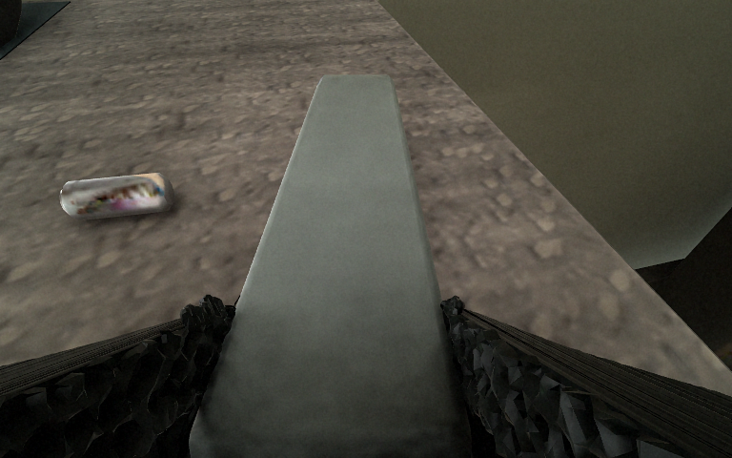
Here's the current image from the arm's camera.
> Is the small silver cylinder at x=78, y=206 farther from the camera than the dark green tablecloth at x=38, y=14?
nope
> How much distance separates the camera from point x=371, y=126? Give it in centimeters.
14.6 centimetres
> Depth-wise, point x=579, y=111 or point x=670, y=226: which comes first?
point x=579, y=111
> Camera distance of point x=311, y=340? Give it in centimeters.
6.6 centimetres
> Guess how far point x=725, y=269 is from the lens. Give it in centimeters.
101.0 centimetres
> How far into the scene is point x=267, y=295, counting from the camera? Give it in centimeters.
7.4 centimetres
